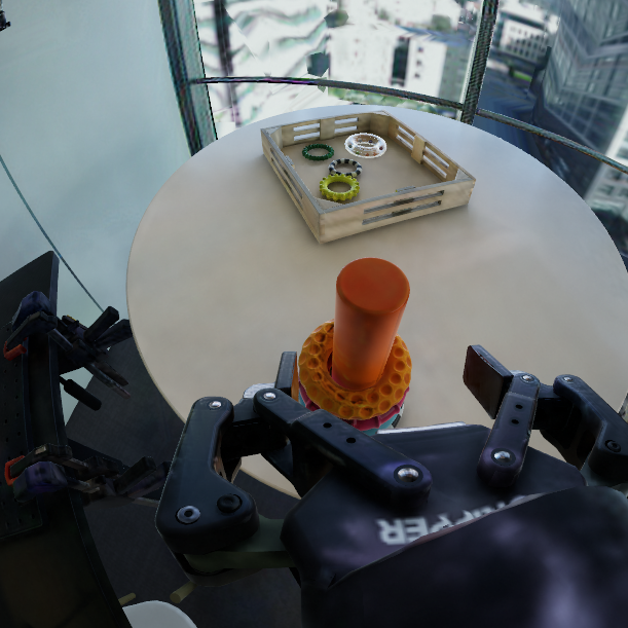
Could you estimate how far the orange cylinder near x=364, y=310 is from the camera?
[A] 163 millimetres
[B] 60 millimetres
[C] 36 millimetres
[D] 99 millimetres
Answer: A
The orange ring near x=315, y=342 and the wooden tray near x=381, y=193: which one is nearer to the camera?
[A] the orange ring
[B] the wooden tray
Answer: A
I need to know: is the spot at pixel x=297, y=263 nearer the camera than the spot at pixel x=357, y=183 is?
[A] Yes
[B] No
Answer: A
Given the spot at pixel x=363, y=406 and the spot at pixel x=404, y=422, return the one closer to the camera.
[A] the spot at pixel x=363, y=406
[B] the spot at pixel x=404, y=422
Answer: A
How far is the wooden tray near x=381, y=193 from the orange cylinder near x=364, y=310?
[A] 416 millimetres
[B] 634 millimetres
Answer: A
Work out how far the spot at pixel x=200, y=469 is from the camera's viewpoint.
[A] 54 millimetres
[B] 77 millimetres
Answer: B
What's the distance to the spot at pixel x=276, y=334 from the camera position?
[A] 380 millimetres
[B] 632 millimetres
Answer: A
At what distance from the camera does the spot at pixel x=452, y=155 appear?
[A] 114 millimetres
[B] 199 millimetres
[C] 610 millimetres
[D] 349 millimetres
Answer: C
